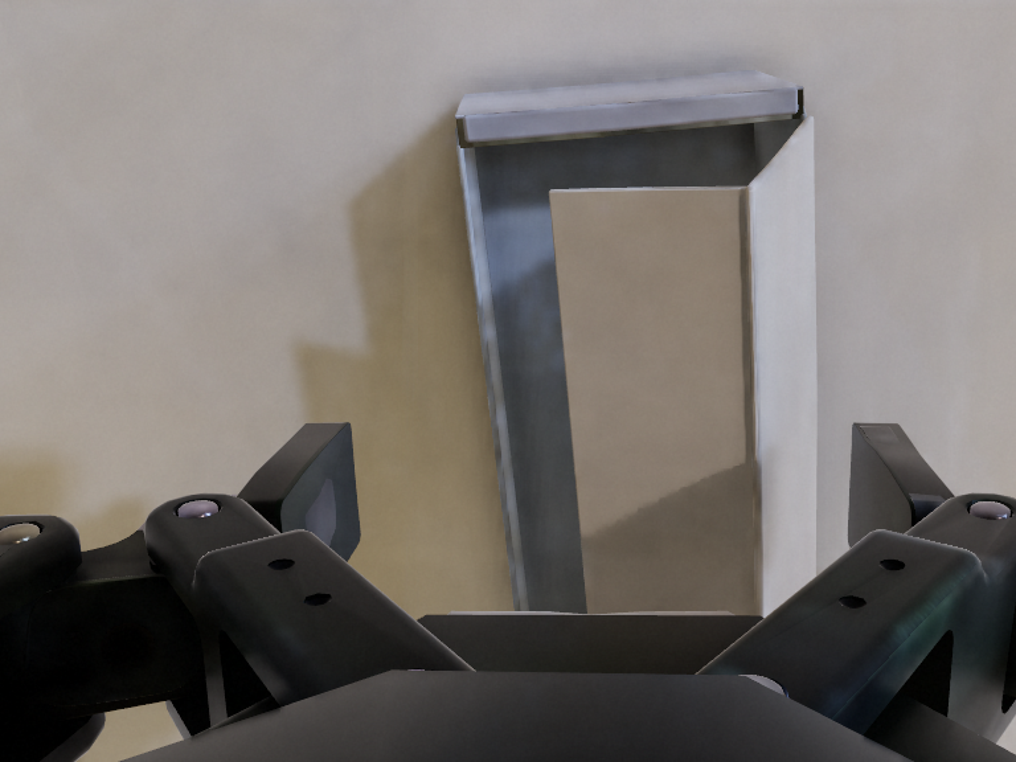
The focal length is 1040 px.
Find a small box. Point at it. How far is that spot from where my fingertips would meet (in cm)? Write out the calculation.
Where the fingertips would meet: pixel (602, 456), depth ≈ 18.0 cm
Small box: pixel (631, 271), depth ≈ 17.2 cm
Forward = object depth - fingertip depth = 17.2 - 18.0 = -0.8 cm
Right of the fingertips ≈ 0.5 cm
Down from the fingertips ≈ -3.1 cm
Total distance = sqrt(forward^2 + right^2 + down^2) = sqrt((-0.8)^2 + 0.5^2 + (-3.1)^2) = 3.2 cm
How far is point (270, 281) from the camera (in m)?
0.278
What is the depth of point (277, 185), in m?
0.269
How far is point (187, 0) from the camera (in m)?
0.252
